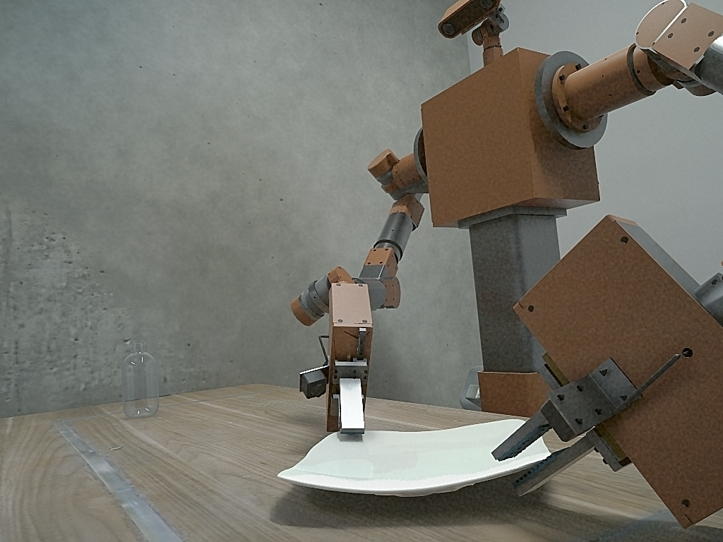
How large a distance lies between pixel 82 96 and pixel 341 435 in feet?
3.976

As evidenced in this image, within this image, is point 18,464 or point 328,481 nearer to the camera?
point 328,481

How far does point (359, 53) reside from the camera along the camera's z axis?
1851 mm

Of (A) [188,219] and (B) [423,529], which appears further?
(A) [188,219]

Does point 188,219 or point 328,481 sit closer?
point 328,481

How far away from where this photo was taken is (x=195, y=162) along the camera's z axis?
60.51 inches

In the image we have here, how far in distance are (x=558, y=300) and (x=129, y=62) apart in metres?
1.435

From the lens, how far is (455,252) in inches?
76.79

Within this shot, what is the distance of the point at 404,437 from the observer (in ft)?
1.933

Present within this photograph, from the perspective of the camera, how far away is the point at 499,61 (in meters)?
1.009

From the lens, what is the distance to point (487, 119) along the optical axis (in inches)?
40.83

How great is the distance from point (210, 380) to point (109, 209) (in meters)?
0.490

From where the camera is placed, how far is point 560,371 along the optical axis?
1.214 feet

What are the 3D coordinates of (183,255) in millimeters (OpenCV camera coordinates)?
(-456, -41, 1491)

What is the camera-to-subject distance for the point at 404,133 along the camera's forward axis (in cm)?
190.3

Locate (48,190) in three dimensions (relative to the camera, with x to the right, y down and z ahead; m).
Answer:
(-0.729, -0.187, 1.351)

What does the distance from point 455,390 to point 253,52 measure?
1.202 metres
